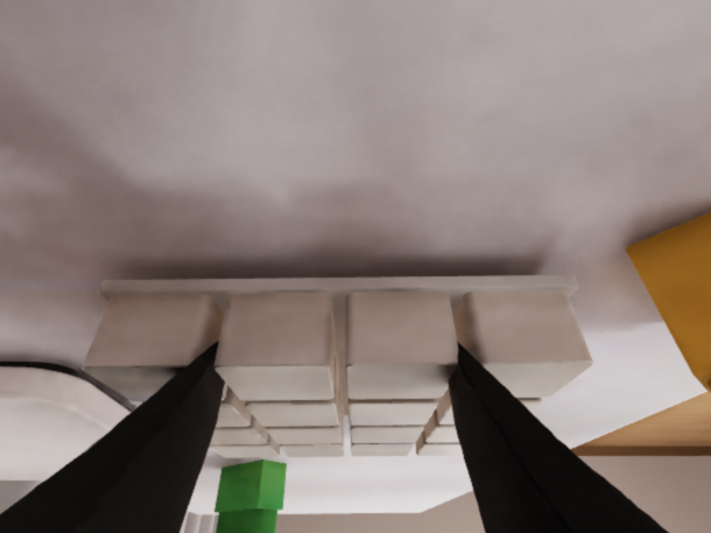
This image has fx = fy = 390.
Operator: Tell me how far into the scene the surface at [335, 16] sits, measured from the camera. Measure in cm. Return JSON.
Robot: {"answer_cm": 6.1}
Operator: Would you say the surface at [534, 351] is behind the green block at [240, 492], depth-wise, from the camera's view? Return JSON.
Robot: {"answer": false}
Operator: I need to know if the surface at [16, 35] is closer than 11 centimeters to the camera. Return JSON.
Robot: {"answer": true}
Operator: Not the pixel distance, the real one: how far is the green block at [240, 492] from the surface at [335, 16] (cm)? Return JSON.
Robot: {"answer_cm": 38.8}
